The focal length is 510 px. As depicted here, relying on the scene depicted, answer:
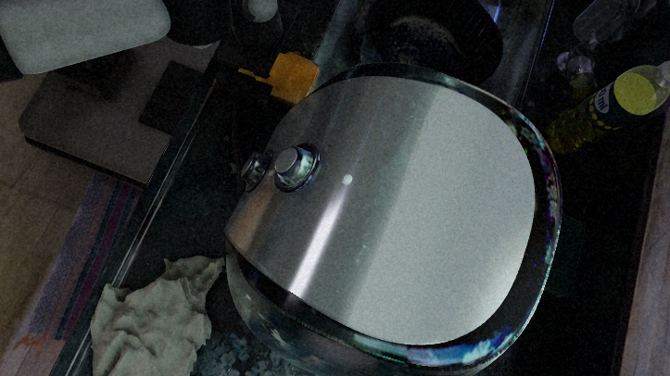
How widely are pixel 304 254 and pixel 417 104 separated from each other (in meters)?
0.14

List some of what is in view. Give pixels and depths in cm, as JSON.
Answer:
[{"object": "grey cloth", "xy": [132, 364], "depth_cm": 56.7}, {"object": "chrome tap", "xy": [569, 61], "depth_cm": 73.8}, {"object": "yellow detergent bottle", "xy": [621, 95], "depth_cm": 58.4}]

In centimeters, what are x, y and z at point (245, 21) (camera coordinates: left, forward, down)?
(8.9, 50.1, -16.5)

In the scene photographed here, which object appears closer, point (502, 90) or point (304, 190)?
point (304, 190)

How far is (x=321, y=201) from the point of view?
36.7 centimetres

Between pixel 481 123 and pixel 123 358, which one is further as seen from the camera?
pixel 123 358

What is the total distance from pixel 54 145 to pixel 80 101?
134mm

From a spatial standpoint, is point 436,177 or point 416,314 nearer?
point 416,314

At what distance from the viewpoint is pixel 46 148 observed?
1392mm

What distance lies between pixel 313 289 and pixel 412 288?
0.07 metres

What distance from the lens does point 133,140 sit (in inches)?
52.52

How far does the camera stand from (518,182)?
36.7cm

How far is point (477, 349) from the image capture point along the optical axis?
33.3 centimetres

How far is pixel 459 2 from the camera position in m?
0.88

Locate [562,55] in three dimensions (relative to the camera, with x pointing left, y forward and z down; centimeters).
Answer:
(-35.4, 78.3, -20.7)

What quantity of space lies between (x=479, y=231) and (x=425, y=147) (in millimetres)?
72

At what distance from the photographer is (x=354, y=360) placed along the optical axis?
1.128ft

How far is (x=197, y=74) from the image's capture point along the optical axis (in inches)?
55.00
